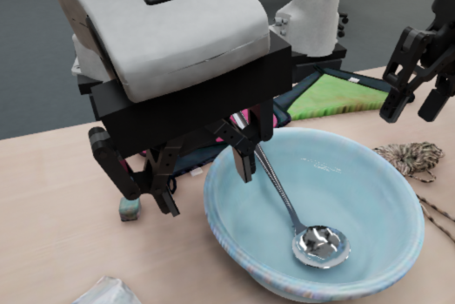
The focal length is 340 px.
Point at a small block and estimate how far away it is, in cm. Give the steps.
Location: (134, 206)
Endpoints: (118, 209), (140, 210)
Span in the image = √((140 - 118)² + (210 - 209)²) = 22 px
True span ≈ 2.9 cm
Depth = focal length × true span / span in the image = 340 × 2.9 / 22 = 44.8 cm
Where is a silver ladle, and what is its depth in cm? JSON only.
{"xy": [270, 172], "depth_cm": 45.8}
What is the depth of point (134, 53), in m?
0.12
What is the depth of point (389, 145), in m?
0.58
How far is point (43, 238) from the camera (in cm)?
43.9
